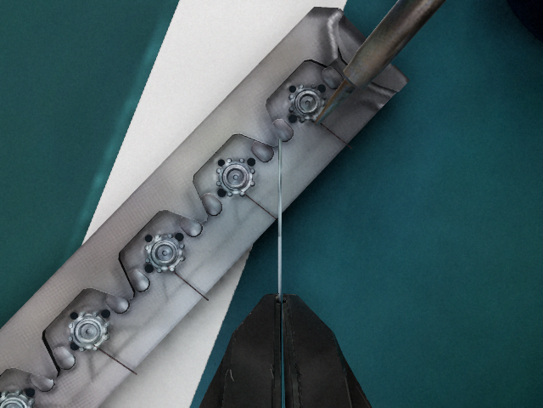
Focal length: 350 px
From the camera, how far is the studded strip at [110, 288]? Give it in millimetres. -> about 99 mm
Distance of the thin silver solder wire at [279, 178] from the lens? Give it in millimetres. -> about 93 mm
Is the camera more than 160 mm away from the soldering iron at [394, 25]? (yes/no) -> no
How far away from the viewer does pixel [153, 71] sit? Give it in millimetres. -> about 112 mm
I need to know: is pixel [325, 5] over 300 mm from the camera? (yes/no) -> no
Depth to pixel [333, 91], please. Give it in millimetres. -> about 105 mm
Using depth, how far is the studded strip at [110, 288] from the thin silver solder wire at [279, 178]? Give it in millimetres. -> about 56 mm
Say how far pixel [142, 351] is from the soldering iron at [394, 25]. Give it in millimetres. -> about 108 mm
